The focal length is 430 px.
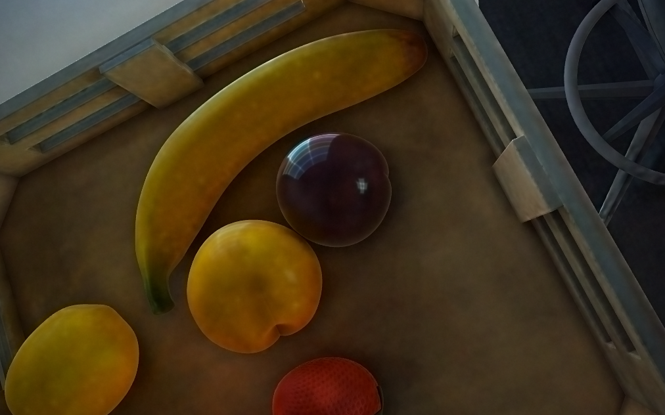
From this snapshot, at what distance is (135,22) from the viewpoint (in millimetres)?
272

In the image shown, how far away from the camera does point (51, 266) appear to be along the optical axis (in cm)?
25.5

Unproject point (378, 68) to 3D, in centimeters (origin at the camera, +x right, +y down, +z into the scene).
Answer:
(2.1, -6.5, 20.3)

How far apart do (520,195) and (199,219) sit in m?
0.152

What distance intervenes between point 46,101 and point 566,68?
1.075m

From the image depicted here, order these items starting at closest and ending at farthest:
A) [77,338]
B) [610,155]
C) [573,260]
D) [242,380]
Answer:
[573,260], [77,338], [242,380], [610,155]

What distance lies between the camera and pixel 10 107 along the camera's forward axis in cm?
21.4

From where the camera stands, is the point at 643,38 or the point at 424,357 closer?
the point at 424,357

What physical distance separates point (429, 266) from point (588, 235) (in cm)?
7.5

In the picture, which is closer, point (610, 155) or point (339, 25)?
point (339, 25)

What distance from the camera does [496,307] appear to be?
8.10 inches

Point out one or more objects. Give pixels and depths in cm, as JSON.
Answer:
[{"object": "yellow banana", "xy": [366, 54], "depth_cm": 20.0}, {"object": "peach", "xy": [259, 291], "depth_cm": 17.5}, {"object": "dark purple plum", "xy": [341, 173], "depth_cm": 18.0}, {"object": "yellow lemon", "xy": [91, 347], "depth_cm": 20.0}]

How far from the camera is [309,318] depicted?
194mm

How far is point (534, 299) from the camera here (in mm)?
203

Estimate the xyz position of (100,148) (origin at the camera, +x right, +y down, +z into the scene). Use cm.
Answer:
(-13.8, -3.5, 25.9)

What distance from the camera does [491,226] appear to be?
0.211 m

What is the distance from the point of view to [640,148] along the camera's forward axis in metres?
1.041

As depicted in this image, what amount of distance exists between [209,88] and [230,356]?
5.90 inches
